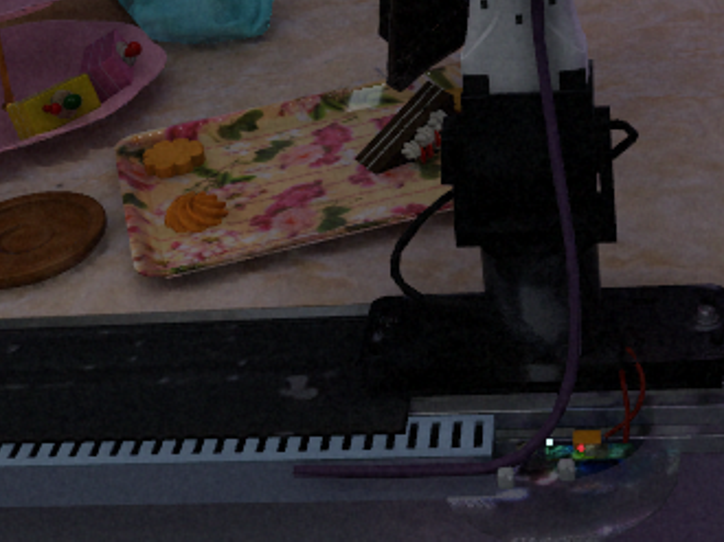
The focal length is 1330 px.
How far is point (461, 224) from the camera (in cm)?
68.7
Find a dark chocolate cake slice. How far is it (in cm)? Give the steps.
Pixel: (387, 152)
Endpoints: (379, 173), (453, 94)
Apparent size = √((453 - 379)² + (173 - 94)²) = 108 px
True size ≈ 7.6 cm
Depth = focal length · true size / apparent size = 1330 · 7.6 / 108 = 93.6 cm
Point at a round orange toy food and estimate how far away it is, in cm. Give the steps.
Pixel: (200, 209)
Endpoints: (167, 211), (228, 211)
Apparent size = 228 - 167 = 61 px
True size ≈ 4.1 cm
Depth = focal length · true size / apparent size = 1330 · 4.1 / 61 = 89.4 cm
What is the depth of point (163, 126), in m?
1.051
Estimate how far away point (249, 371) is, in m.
0.749
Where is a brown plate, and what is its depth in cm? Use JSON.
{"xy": [40, 220], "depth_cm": 91.8}
